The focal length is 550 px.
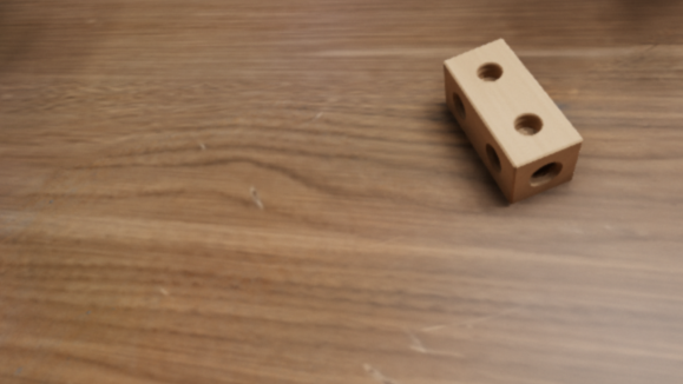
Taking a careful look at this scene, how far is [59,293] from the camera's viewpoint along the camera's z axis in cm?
23.2

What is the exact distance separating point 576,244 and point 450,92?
0.080 metres

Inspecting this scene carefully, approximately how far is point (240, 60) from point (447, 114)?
116 millimetres

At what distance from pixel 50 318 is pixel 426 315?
15.4 cm

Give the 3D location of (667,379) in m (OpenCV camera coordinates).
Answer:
(0.101, 0.058, 0.170)

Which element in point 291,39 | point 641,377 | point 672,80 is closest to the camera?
point 641,377

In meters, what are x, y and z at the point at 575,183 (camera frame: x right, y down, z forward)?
(0.091, -0.003, 0.212)

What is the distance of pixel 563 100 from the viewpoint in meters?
0.233

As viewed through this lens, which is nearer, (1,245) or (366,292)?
(366,292)

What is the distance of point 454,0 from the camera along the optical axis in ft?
0.917

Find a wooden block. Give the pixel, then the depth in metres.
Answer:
(545, 161), 0.194 metres

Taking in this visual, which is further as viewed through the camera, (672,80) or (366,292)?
(672,80)

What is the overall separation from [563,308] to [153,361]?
5.90 inches

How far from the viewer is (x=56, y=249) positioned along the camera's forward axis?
24.5cm

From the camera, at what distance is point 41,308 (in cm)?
23.0

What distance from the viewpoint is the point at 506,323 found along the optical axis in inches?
7.42

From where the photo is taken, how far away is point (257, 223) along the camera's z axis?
9.08 inches

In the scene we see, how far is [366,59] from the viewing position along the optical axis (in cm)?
27.0
